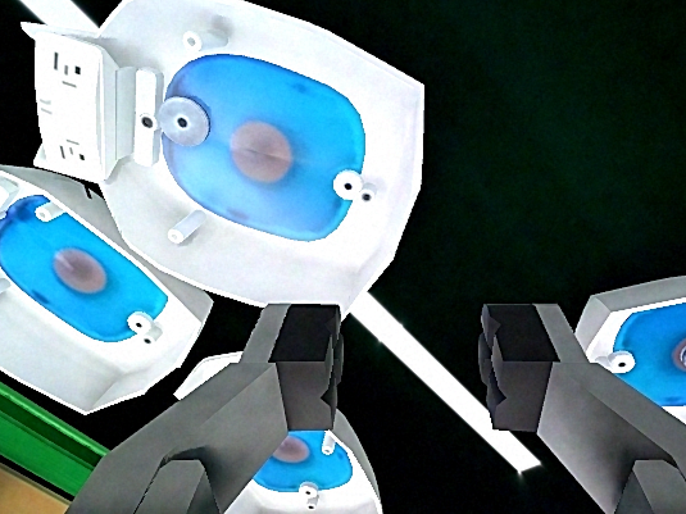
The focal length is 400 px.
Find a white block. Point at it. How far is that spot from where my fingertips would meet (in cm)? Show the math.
Where the fingertips would meet: pixel (411, 323), depth ≈ 8.8 cm
White block: pixel (69, 107), depth ≈ 11.5 cm
Ahead = object depth - fingertip depth = 11.5 - 8.8 = 2.7 cm
Right of the fingertips ≈ -9.7 cm
Down from the fingertips ≈ -5.4 cm
Distance = √(ahead² + right² + down²) = √(2.7² + (-9.7)² + (-5.4)²) = 11.4 cm
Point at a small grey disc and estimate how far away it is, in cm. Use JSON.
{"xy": [185, 110], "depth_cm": 12.7}
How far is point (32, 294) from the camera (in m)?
0.17
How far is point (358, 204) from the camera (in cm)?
13.9
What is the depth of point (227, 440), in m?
0.06
